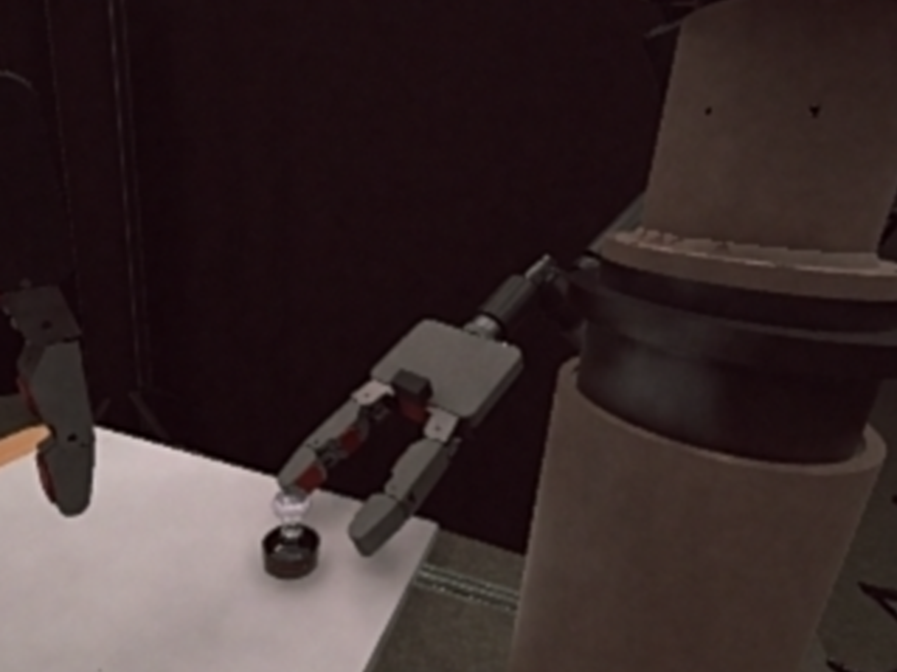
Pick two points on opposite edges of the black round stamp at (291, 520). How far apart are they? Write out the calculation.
True span: about 7.3 cm
Edge pixels: (291, 486), (291, 570)
Span in the image = 570 - 486 = 84 px
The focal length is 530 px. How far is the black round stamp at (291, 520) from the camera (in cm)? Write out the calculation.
Distance from the camera = focal length * true span / span in the image = 530 * 7.3 / 84 = 46.1 cm
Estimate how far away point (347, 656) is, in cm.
40.8
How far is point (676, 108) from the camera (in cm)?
24.9
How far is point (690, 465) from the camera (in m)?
0.234
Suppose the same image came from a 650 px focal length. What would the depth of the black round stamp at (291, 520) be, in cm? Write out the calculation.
Distance from the camera = focal length * true span / span in the image = 650 * 7.3 / 84 = 56.5 cm
